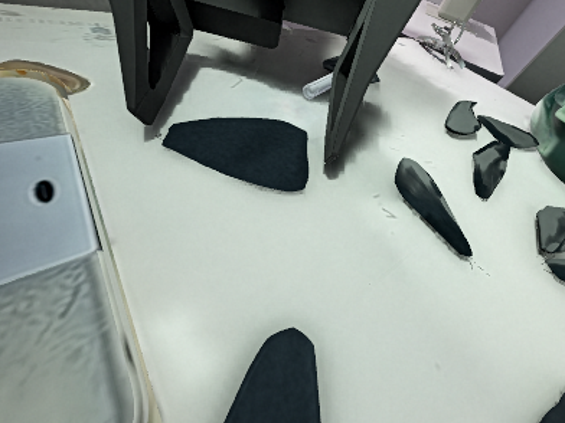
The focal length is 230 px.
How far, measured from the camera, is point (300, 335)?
68 millimetres

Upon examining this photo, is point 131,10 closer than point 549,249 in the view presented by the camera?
Yes

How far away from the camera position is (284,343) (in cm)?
6.6

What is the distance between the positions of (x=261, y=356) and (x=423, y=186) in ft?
0.384

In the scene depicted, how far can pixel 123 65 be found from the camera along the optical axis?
85 millimetres

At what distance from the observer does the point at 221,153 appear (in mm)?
108

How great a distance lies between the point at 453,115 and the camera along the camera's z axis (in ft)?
0.616

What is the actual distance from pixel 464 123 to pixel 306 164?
0.542 feet

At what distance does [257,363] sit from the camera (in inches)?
2.46

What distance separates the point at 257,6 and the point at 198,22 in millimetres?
37

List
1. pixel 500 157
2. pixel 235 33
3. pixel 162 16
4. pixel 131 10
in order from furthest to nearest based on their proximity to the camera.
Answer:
pixel 500 157 → pixel 235 33 → pixel 162 16 → pixel 131 10

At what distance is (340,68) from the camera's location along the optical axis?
125 millimetres

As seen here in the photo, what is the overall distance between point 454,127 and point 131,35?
219 mm

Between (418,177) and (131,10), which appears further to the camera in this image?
(418,177)

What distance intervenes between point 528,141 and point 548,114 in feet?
0.113

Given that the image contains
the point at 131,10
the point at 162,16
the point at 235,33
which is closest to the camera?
the point at 131,10

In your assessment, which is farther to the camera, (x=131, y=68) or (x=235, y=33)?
(x=235, y=33)

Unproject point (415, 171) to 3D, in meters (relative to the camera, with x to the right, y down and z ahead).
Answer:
(0.080, -0.024, 0.130)

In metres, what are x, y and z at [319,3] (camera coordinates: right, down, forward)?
(0.022, -0.122, 0.125)

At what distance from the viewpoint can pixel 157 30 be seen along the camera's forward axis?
0.385 feet

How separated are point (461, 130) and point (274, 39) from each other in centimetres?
16.3

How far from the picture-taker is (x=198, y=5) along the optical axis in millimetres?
118

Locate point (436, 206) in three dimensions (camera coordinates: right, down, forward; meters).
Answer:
(0.081, -0.003, 0.115)
